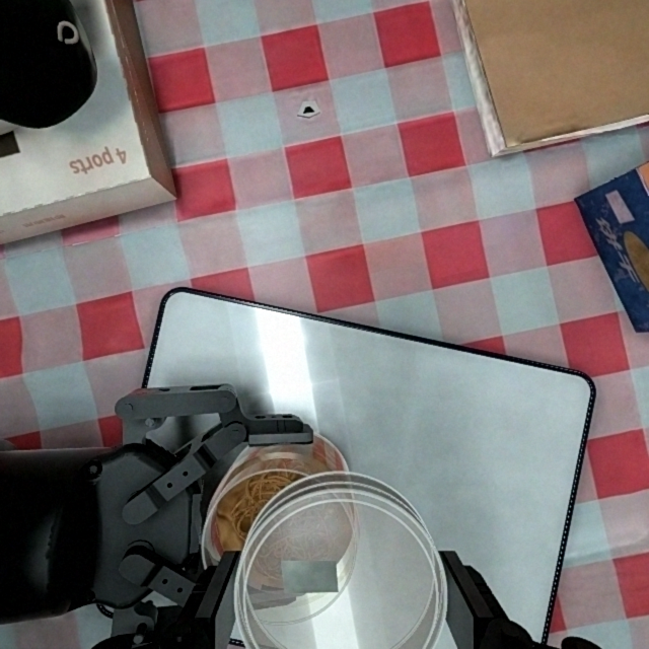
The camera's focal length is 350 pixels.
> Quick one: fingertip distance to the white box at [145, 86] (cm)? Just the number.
30.8
